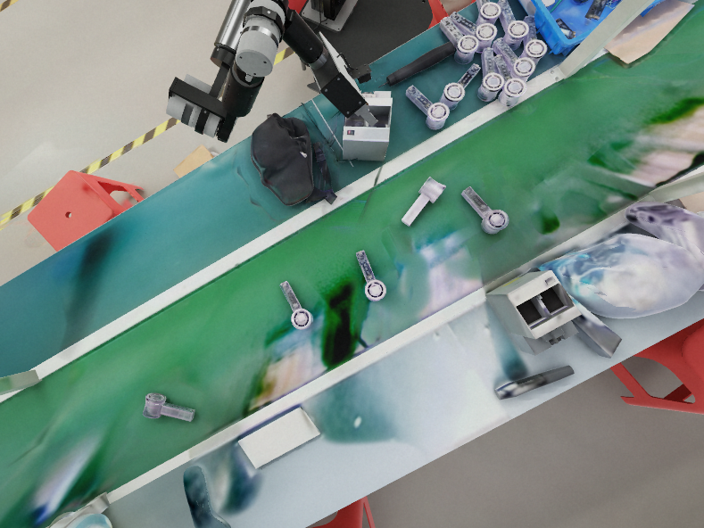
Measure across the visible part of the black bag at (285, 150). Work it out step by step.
Real size ≈ 28.9 cm
Edges: (274, 113), (301, 201)
Size in the image = √((301 − 274)² + (201 − 113)²) = 92 px
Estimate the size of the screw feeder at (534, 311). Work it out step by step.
Real size ≈ 17.3 cm
Edges: (507, 329), (565, 291)
Size in the image = √((565 − 507)² + (329 − 291)²) = 69 px
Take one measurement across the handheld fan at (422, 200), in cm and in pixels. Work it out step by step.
Real size ≈ 14.7 cm
Edges: (406, 224), (437, 181)
Size in the image = √((437 − 406)² + (224 − 181)²) = 53 px
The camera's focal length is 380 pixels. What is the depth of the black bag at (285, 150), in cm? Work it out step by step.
Distance from the camera = focal length × real size ÷ size in the image = 380 × 28.9 ÷ 92 = 119.4 cm
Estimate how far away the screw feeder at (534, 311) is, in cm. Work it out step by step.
Distance from the camera = focal length × real size ÷ size in the image = 380 × 17.3 ÷ 69 = 95.3 cm
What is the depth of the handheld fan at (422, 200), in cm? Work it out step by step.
Distance from the camera = focal length × real size ÷ size in the image = 380 × 14.7 ÷ 53 = 105.4 cm
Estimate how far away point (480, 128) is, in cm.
111.4
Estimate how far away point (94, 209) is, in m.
1.490
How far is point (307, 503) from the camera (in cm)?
106.1
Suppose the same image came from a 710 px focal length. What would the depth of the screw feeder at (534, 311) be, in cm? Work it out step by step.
Distance from the camera = focal length × real size ÷ size in the image = 710 × 17.3 ÷ 69 = 178.0 cm
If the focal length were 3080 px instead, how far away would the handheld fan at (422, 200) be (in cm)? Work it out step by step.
Distance from the camera = focal length × real size ÷ size in the image = 3080 × 14.7 ÷ 53 = 854.3 cm
